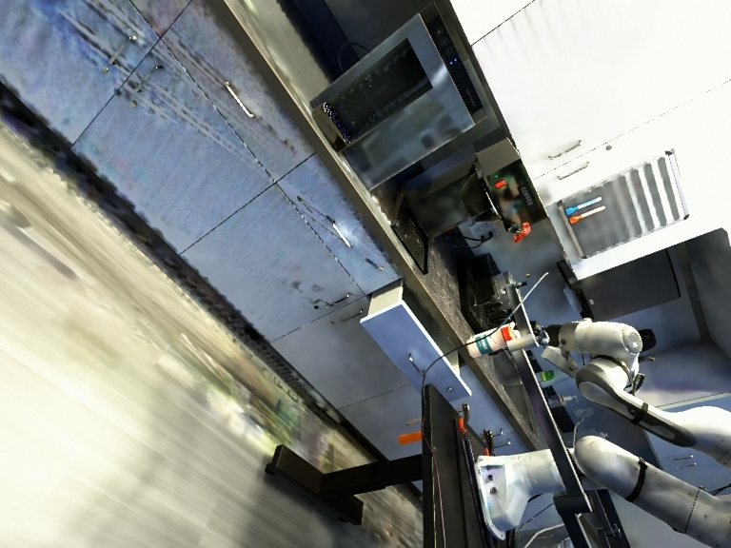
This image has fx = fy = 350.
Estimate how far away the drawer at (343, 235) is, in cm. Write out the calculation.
Real size ≈ 49.7 cm
Endpoints: (295, 167), (381, 287)
Size in pixels = sqrt((381 - 295)^2 + (287 - 167)^2) = 148 px
Distance = focal length * real size / size in pixels = 350 * 49.7 / 148 = 117.5 cm
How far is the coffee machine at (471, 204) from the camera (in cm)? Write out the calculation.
Real size ≈ 44.6 cm
Endpoints: (402, 244), (528, 173)
Size in pixels = sqrt((528 - 402)^2 + (244 - 173)^2) = 145 px
Distance = focal length * real size / size in pixels = 350 * 44.6 / 145 = 107.7 cm
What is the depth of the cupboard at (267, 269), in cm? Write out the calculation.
Real size ≈ 49.7 cm
Endpoints: (227, 218), (309, 322)
Size in pixels = sqrt((309 - 227)^2 + (322 - 218)^2) = 132 px
Distance = focal length * real size / size in pixels = 350 * 49.7 / 132 = 131.8 cm
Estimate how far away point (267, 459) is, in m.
1.439
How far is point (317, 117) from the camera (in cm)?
101.1
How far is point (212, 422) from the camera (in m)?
1.307
